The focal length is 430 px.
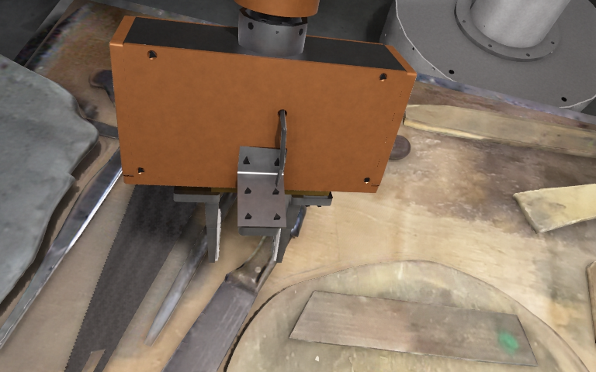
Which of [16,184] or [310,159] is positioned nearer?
[310,159]

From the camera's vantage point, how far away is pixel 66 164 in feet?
1.67

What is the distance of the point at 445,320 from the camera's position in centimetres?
50.3

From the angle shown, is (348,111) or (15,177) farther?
(15,177)

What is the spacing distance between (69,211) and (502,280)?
57.6 cm

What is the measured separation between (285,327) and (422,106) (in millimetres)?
413

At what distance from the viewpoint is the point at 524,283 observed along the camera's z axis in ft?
1.91

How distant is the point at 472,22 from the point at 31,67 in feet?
2.96

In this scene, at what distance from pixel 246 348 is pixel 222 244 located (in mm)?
141

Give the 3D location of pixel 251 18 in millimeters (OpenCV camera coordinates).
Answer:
(-23, -83, 213)

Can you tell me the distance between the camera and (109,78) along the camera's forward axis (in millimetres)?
643

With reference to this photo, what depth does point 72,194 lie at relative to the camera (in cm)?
57.2

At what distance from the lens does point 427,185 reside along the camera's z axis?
0.64 meters

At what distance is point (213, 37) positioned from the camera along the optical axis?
22.7cm

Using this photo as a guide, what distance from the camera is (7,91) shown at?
1.788 ft

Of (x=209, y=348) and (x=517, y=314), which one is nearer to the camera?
(x=209, y=348)

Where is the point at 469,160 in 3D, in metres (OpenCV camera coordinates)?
(0.265, -0.040, 0.671)

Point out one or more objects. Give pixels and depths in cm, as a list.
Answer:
- hand saw (157,225): 54.8 cm
- pale wooden board (543,208): 62.7 cm
- dark machete (219,333): 49.5 cm
